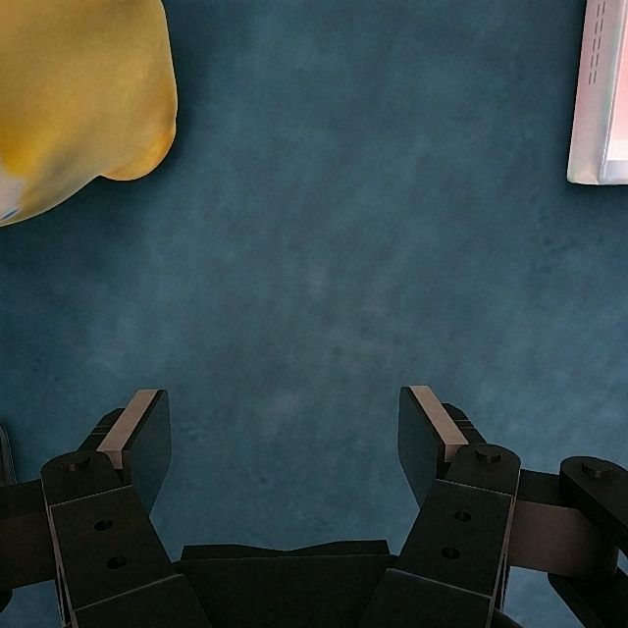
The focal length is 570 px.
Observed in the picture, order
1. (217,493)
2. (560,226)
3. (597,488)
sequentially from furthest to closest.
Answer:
(217,493) > (560,226) > (597,488)

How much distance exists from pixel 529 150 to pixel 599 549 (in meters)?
0.145

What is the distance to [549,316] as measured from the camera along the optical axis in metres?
0.219

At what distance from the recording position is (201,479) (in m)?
0.232

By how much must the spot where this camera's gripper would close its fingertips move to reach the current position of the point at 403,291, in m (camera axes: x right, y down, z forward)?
(0.042, -0.038, 0.062)

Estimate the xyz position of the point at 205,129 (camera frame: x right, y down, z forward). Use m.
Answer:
(-0.038, -0.064, 0.197)

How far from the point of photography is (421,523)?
0.080 metres

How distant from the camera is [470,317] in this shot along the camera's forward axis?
0.716ft

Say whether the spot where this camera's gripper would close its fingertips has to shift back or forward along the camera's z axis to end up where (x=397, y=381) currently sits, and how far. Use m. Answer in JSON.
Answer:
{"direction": "forward", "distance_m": 0.072}

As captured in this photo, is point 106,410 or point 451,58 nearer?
point 451,58

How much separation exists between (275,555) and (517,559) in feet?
0.167

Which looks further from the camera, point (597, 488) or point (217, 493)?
point (217, 493)

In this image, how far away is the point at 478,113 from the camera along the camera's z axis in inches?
7.83

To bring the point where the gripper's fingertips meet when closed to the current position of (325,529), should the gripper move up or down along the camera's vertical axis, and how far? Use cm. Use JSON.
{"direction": "down", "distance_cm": 6.2}

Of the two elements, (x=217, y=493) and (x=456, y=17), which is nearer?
(x=456, y=17)

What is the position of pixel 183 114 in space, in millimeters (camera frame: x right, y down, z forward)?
(-45, -69, 196)

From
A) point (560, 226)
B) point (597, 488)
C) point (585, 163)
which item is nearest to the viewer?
point (597, 488)

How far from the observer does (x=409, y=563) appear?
72 mm

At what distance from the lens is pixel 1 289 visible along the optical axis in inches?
8.24

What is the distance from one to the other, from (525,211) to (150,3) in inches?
5.59

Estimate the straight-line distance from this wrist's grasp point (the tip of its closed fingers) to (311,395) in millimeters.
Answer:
72

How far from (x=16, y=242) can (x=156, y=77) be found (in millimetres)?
93

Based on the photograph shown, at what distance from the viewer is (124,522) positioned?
0.080m

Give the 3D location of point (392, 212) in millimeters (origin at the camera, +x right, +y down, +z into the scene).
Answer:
(29, -37, 207)

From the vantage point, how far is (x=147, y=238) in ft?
0.677

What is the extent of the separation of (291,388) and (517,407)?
0.092 metres

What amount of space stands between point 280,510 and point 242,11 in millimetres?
190
